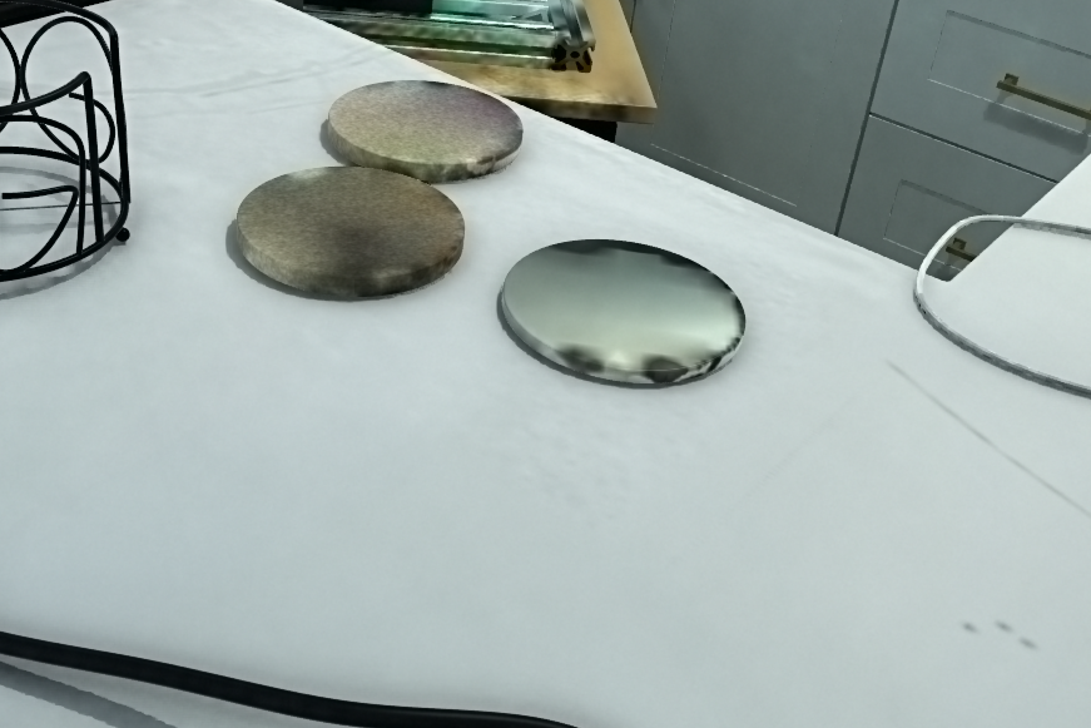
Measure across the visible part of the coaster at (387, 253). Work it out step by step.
True size: about 9.7 cm
Edge pixels: (236, 231), (464, 231)
Apparent size = 464 - 236 = 228 px
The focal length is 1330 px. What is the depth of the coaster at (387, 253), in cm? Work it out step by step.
Depth = focal length * true size / apparent size = 1330 * 9.7 / 228 = 56.6 cm
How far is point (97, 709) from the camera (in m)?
0.36
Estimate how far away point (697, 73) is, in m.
2.29
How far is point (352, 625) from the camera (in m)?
0.40
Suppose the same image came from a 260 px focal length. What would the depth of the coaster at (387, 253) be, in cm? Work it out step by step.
Depth = focal length * true size / apparent size = 260 * 9.7 / 228 = 11.1 cm
